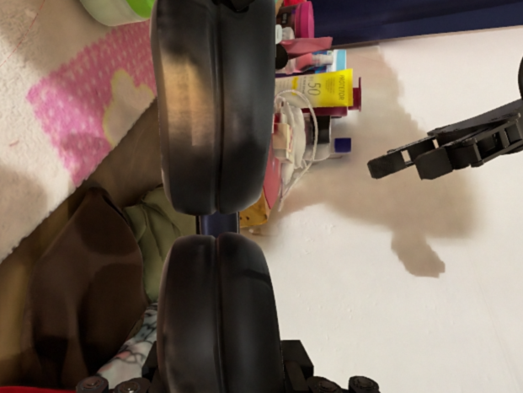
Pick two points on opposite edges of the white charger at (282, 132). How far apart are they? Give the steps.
Real span ≈ 9.4 cm
Opposite edges: (282, 101), (282, 162)
Apparent span = 162 - 101 = 61 px
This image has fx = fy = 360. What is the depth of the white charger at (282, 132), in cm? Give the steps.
Depth = focal length * real span / apparent span = 360 * 9.4 / 61 = 55.5 cm
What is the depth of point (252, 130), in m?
0.087
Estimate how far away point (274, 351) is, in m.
0.092
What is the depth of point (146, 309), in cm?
27.6
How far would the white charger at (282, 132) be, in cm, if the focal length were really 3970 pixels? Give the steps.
Depth = focal length * real span / apparent span = 3970 * 9.4 / 61 = 611.8 cm
